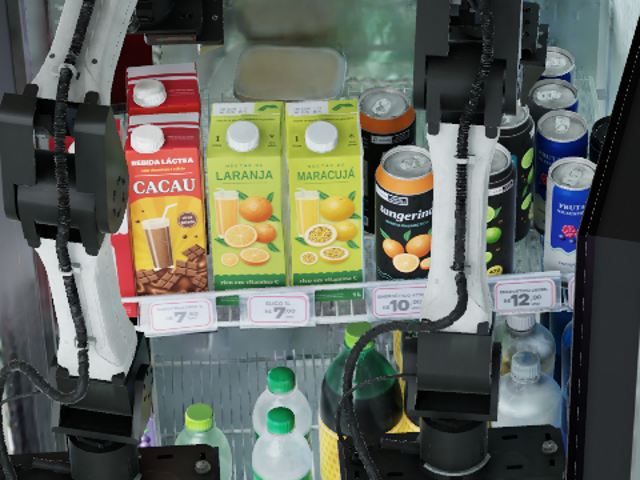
**Question:** Give me the depth of the chocolate drink price tag at (158, 322).
**Answer:** around 2.94 m

**Question:** In the actual world, the juice price tag at (267, 315) is how far from the green juice carton at (327, 256)?
**Answer:** around 0.09 m

**Question:** Please compute the straight-line distance between the chocolate drink price tag at (158, 322) and the surface at (460, 192).
**Answer:** around 0.49 m

**Question:** Does the surface at (104, 55) fall at a range of less than 3.2 m from the camera? True or false?
**Answer:** true

